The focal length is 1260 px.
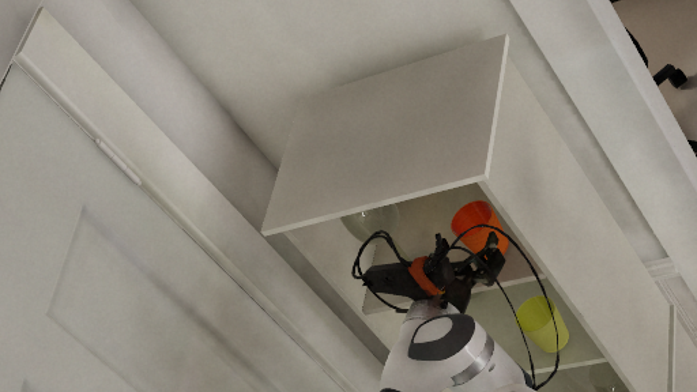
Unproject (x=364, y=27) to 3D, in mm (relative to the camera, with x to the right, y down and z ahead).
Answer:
(26, -283, 2116)

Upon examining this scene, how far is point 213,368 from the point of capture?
208.9cm

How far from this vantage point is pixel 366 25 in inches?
83.10

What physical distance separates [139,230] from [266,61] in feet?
1.306

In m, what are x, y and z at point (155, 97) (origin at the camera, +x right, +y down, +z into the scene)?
(-0.330, -0.169, 2.158)

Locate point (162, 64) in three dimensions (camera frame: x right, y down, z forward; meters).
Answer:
(-0.324, -0.229, 2.197)

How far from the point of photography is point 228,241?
2198 mm

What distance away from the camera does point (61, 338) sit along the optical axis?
178.9 cm

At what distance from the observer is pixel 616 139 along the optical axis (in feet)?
7.199

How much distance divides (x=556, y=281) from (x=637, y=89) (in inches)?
14.04

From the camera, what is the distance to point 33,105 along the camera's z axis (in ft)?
6.200

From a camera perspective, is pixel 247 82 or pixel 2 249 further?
pixel 247 82

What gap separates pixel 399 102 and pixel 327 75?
201 mm

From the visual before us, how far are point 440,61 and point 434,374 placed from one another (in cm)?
56.1

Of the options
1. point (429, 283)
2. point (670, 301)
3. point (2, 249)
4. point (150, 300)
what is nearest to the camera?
point (2, 249)

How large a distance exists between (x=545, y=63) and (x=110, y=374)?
2.862 feet

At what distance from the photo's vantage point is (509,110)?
6.620 feet

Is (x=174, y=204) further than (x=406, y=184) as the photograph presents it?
Yes

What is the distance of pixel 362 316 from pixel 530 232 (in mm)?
376

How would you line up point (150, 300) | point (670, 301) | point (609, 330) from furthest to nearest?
point (670, 301) > point (609, 330) > point (150, 300)

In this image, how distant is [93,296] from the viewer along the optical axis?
1883mm

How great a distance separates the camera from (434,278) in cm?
186.9

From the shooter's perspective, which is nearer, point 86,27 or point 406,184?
point 406,184
